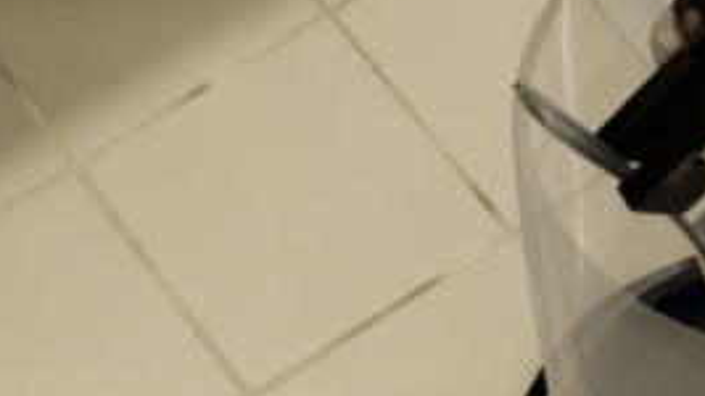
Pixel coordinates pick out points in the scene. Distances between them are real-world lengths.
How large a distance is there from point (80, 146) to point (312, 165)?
8.2 cm

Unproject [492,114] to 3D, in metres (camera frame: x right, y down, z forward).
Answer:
(0.049, -0.029, 1.436)

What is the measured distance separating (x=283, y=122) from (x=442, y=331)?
100 mm

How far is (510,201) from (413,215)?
0.113 feet

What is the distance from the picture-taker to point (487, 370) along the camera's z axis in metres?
1.386

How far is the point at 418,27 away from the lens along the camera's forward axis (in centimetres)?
145.5

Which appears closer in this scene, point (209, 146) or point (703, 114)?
point (703, 114)

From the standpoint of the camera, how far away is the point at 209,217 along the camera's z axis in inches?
55.82

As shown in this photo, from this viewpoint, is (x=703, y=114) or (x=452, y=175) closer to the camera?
(x=703, y=114)

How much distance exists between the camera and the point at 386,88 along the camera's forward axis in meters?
1.443

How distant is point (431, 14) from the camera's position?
1.457 m

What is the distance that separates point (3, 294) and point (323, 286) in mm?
110

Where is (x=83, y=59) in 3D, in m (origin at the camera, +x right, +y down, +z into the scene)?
(-0.096, -0.049, 1.451)

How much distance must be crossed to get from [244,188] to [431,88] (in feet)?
0.253

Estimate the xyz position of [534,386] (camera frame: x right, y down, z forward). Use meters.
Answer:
(0.062, 0.064, 1.377)

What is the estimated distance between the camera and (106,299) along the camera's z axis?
1.403 m

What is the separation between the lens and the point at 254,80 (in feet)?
4.742

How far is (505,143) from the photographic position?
4.692 feet

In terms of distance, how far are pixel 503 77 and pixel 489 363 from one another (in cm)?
11.4

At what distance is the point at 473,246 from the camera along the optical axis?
1410mm

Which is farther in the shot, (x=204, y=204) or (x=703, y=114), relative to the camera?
(x=204, y=204)
